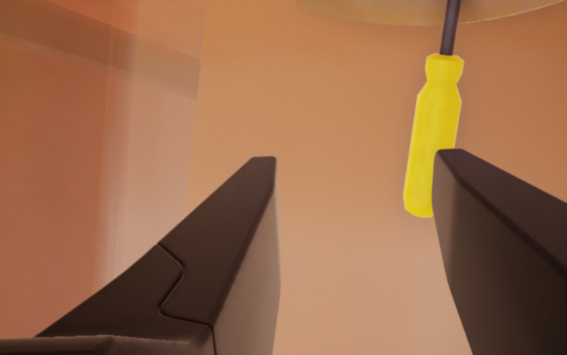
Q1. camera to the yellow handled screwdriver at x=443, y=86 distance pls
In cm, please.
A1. 16.8

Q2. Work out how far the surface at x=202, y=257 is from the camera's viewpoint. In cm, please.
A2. 7.3

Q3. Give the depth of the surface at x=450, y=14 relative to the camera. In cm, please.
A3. 16.5

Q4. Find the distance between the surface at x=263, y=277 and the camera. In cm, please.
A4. 8.6

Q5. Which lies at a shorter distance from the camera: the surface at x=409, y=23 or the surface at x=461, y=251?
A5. surface at x=461, y=251

